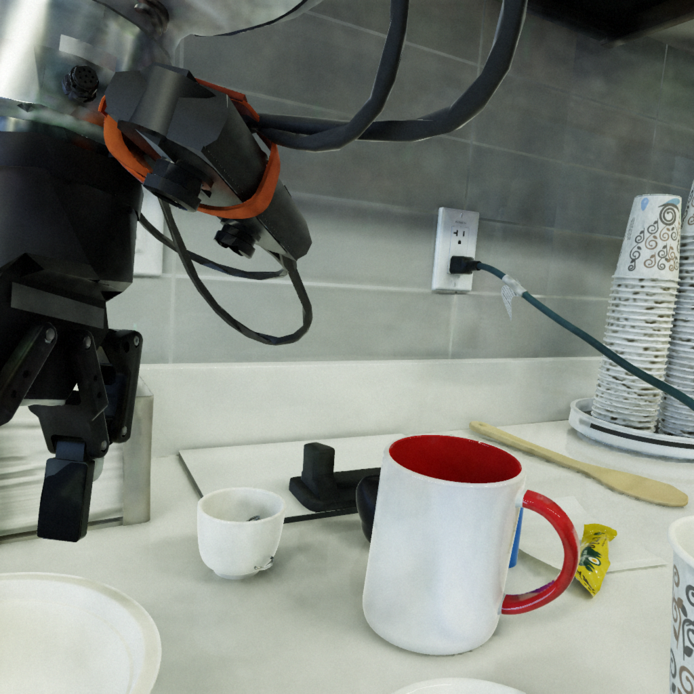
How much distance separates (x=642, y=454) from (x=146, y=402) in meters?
0.67

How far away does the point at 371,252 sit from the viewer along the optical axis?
2.439 ft

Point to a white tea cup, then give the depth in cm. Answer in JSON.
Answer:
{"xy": [218, 549], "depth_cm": 38.5}

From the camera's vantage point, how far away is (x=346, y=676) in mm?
314

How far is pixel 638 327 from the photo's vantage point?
78.3cm

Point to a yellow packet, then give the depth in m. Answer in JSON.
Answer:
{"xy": [588, 568], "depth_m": 0.428}

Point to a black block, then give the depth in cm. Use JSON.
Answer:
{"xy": [318, 466], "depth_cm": 52.3}

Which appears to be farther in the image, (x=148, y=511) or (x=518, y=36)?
(x=148, y=511)

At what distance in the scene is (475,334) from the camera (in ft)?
2.79

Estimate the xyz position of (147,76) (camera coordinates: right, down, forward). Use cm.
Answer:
(-6.3, -8.6, 17.8)

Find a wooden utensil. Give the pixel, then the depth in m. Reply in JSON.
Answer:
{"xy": [660, 494], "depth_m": 0.620}

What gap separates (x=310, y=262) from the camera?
2.310 feet

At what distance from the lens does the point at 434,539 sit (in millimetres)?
326

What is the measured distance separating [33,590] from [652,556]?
1.527 ft

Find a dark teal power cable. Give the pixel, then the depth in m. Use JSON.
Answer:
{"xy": [516, 287], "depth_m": 0.702}

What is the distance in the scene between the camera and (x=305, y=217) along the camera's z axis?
692 millimetres

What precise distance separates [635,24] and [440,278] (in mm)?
479

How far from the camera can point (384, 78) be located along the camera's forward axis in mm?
145

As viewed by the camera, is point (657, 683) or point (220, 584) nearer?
point (657, 683)

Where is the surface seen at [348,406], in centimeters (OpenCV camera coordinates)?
(0.1, 7.8, 74.3)

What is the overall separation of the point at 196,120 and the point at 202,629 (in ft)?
0.98

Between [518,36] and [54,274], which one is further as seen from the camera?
[54,274]
